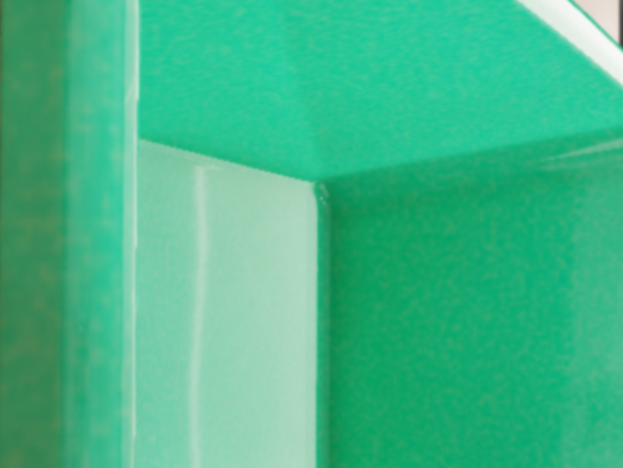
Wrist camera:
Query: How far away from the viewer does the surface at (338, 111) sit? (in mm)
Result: 440 millimetres from the camera.
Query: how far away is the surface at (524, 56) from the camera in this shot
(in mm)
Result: Its depth is about 406 millimetres.
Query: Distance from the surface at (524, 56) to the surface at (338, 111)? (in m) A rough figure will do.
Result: About 0.06 metres.
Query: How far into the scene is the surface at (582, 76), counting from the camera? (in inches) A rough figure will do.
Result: The camera is 17 inches from the surface at (582, 76).
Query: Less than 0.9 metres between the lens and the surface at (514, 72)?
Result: Yes
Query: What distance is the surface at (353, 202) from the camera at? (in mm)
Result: Close to 563 millimetres.
